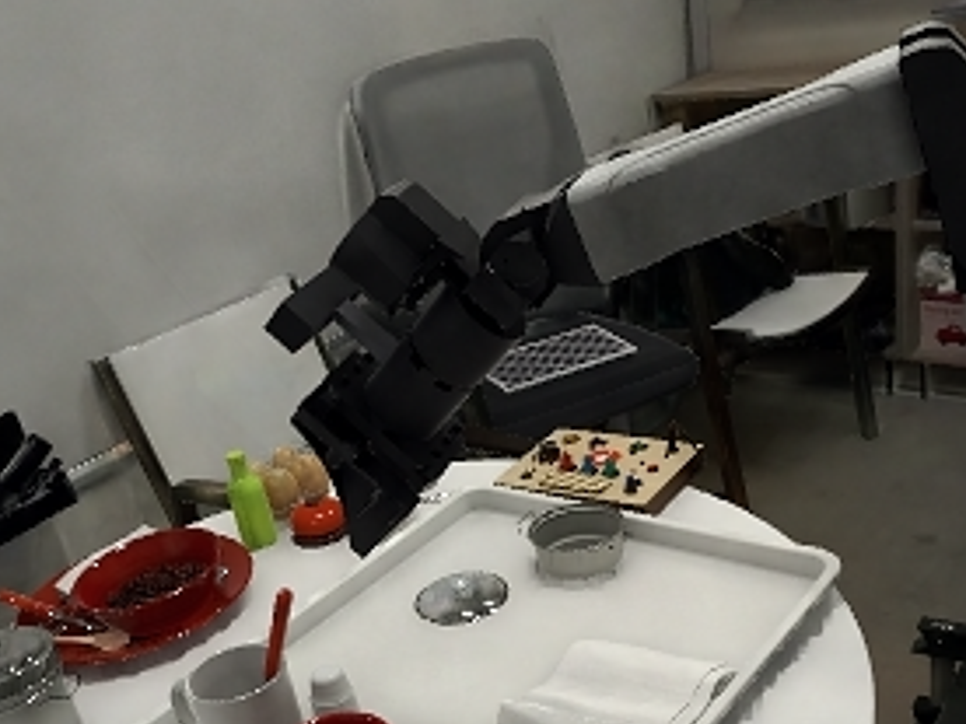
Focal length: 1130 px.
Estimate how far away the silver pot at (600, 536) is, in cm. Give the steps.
Actual span ≈ 9.5 cm
Edge pixels: (535, 549), (625, 531)
Span in the image = √((625 - 535)² + (549 - 531)²) = 92 px
Distance = focal length · actual span / span in the image = 1130 · 9.5 / 92 = 116.7 cm
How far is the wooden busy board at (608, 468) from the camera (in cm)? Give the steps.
Actual span ≈ 19.8 cm
Edge pixels: (525, 455), (689, 482)
Span in the image = √((689 - 525)² + (482 - 455)²) = 166 px
Distance = focal length · actual span / span in the image = 1130 · 19.8 / 166 = 134.8 cm
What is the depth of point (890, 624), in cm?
219.3
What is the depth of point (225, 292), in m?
2.182
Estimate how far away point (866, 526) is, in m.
2.522
